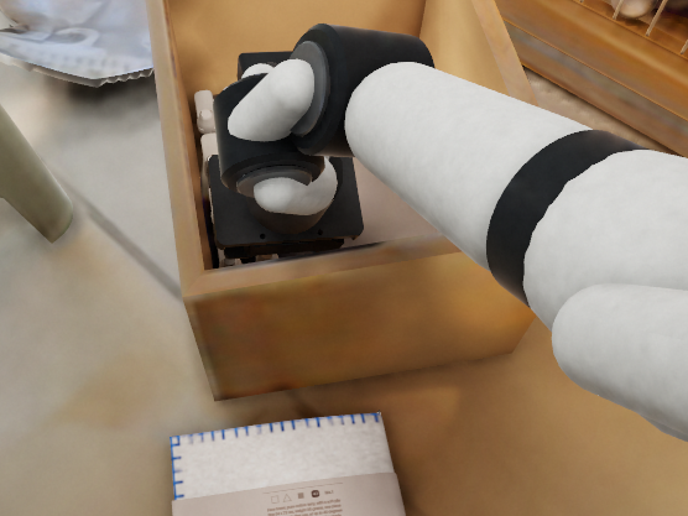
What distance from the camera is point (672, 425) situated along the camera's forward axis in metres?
0.190

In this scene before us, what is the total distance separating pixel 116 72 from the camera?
0.737 m

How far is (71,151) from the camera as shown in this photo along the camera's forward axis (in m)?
0.753

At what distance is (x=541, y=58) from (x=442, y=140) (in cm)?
54.9

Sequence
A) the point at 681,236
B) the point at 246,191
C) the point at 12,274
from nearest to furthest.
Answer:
the point at 681,236 → the point at 246,191 → the point at 12,274

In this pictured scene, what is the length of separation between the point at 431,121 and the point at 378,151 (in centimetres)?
3.4

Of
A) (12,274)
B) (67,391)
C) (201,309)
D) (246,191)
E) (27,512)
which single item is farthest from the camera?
(12,274)

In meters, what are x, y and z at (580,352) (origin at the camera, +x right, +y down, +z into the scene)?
(0.061, 0.025, 0.215)

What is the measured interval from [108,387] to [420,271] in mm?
301

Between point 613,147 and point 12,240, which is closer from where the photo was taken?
point 613,147

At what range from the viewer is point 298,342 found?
560mm

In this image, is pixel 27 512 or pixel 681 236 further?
pixel 27 512

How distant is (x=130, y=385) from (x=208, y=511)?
13.5cm

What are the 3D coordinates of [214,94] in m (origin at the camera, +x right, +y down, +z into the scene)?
(-0.121, -0.153, 0.721)

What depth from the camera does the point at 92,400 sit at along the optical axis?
0.633 meters

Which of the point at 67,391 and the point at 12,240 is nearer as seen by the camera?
the point at 67,391

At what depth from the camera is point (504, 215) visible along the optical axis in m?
0.266

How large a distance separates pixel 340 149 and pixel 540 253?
158 millimetres

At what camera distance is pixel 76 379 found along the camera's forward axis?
64.0cm

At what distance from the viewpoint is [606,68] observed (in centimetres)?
72.2

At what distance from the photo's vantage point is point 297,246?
0.548 metres

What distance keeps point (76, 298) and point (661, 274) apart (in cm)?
56.3

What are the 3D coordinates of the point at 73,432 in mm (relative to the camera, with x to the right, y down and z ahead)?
(-223, 145, 619)
